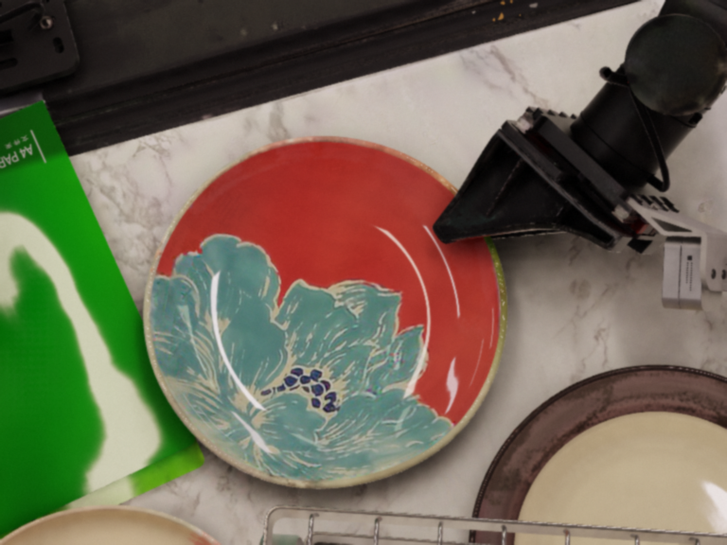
(1) Depth of the red teal flower plate at 361,302 from the viewer? No need to be exact. Write numbers in words.
Solution: One hundred fifty-seven centimetres.
(2) In this picture, how far from the camera is point 619,243? No need to be exact. Write numbers in words.
Solution: One hundred forty-nine centimetres.
(3) From where the camera is, is the silver metal dish rack at 608,535 the more distant one compared to point 414,148?
Solution: No.
(4) Seen from the camera, which is farther off, point 707,43 or point 383,63?
Solution: Point 383,63.
(5) How far is point 154,407 from where the picture was taken? No need to be exact. Write numbers in words.
Solution: One hundred fifty-seven centimetres.
(6) Please tell me the depth of point 531,192 as seen from the camera. No need to be exact. Write numbers in words.
Solution: One hundred fifty-three centimetres.
(7) For this image, is point 54,49 less than 300 centimetres away from the camera?
Solution: Yes.
